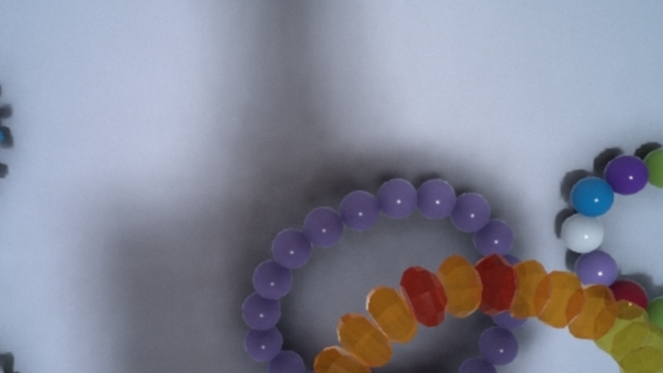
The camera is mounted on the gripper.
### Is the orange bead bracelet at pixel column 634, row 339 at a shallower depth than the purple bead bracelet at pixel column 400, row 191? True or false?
true

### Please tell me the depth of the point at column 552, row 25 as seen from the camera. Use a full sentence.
Along the camera's viewing axis, the point at column 552, row 25 is 15.8 cm out.

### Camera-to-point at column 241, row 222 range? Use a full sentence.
Seen from the camera, the point at column 241, row 222 lies at a depth of 16.5 cm.

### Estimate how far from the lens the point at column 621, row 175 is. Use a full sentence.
From the lens, the point at column 621, row 175 is about 15.2 cm away.

